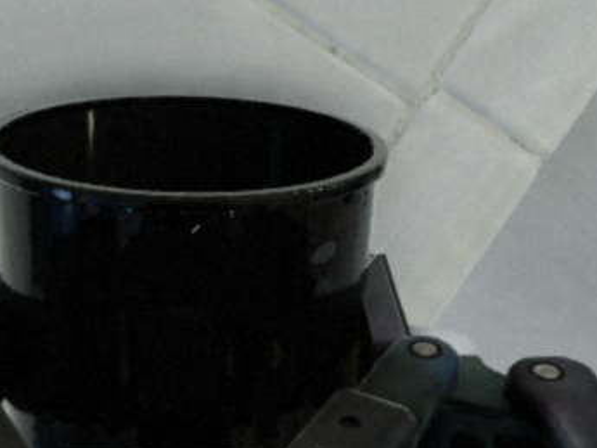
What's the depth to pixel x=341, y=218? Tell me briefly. 17.8 cm.
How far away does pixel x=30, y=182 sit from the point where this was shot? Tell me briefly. About 16.6 cm.
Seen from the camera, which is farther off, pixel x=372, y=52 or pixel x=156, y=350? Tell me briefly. Farther: pixel x=372, y=52
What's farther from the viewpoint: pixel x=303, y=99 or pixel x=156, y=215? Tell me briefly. Pixel x=303, y=99 is the more distant one.
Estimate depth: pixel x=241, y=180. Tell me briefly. Looks like 23.4 cm.
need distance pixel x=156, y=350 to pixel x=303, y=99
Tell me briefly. Close to 9.3 cm.
